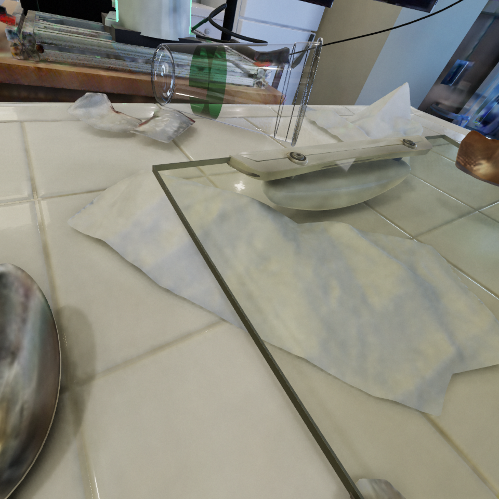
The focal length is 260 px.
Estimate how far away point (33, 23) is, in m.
0.468
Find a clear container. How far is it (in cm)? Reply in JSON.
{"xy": [259, 73], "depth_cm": 22.1}
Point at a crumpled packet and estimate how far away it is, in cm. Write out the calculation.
Pixel: (160, 128)
Endpoints: (71, 104), (184, 130)
Size in pixels = √((184 − 71)² + (130 − 104)²) = 116 px
Physical size ≈ 9.2 cm
Depth = focal length × physical size ÷ size in pixels = 260 × 9.2 ÷ 116 = 20.6 cm
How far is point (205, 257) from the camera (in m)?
0.091
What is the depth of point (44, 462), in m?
0.073
